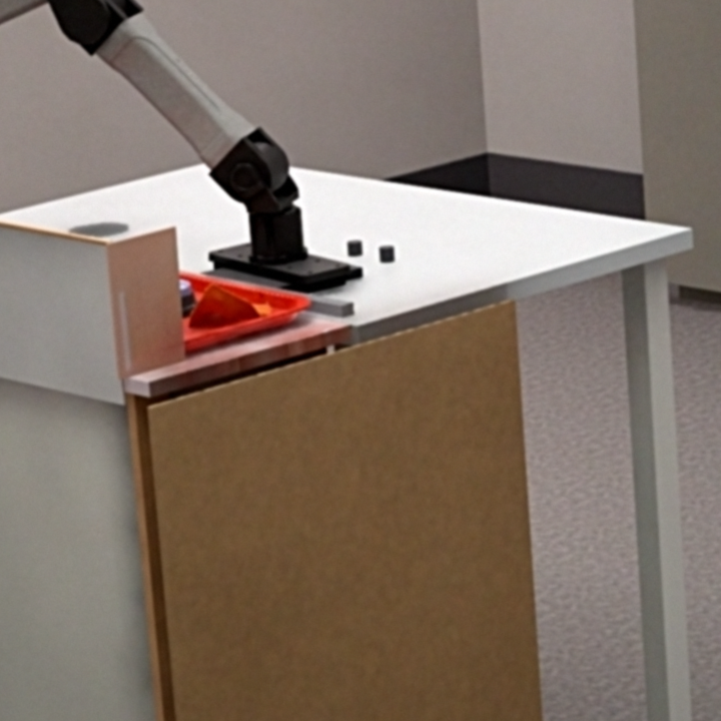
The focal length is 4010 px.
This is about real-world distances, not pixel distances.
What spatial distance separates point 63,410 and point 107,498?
11.2 cm

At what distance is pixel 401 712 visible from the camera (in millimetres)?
4585

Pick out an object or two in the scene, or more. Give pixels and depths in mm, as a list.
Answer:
- orange cloth (216, 296): 4448 mm

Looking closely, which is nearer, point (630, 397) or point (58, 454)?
point (58, 454)

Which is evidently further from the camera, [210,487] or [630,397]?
[630,397]

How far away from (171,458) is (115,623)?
0.256m

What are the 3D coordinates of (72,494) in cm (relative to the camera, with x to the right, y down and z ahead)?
(-32.1, 15.0, 446.5)

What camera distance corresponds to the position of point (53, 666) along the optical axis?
14.986ft

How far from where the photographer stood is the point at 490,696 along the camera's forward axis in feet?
15.354

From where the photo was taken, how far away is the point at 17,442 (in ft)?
14.835

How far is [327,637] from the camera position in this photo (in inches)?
176.75

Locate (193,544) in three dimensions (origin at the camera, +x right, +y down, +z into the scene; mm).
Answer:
(-181, 199, 4336)

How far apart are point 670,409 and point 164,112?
72.8cm

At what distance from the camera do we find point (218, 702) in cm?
439.2

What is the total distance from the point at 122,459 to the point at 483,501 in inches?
18.73

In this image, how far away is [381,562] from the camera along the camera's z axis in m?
4.531

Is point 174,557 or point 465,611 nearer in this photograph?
point 174,557

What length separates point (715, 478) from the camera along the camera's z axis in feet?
20.986
